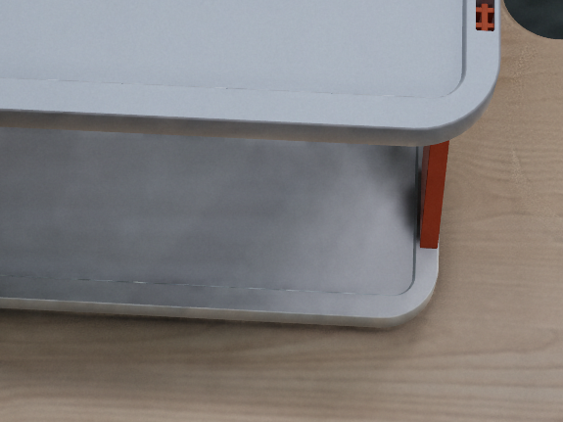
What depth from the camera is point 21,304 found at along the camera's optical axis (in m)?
0.443

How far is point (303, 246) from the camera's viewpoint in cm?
44.5

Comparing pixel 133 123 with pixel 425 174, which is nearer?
pixel 133 123

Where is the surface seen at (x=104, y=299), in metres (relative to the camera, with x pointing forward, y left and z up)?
(0.437, 0.070, -0.035)

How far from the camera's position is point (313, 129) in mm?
289

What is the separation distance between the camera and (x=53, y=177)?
461 mm

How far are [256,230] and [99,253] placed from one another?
63 mm

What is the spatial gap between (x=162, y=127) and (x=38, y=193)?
0.179m

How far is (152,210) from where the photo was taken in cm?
45.4

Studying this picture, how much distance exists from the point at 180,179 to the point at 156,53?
0.535 ft

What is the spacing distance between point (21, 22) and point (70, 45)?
0.016 m

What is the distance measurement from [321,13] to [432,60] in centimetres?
3.3

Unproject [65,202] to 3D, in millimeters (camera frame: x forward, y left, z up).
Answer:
(456, 88, 3)

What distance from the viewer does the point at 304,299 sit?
0.434 metres

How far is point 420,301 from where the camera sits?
1.419 feet

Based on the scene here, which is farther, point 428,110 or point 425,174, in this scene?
point 425,174

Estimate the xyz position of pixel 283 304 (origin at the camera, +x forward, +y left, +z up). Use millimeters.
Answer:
(434, -1, -37)

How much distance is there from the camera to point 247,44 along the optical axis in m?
0.299

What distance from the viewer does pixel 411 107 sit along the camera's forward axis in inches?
11.33

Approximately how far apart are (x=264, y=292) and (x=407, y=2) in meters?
0.165

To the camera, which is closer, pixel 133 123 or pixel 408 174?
pixel 133 123
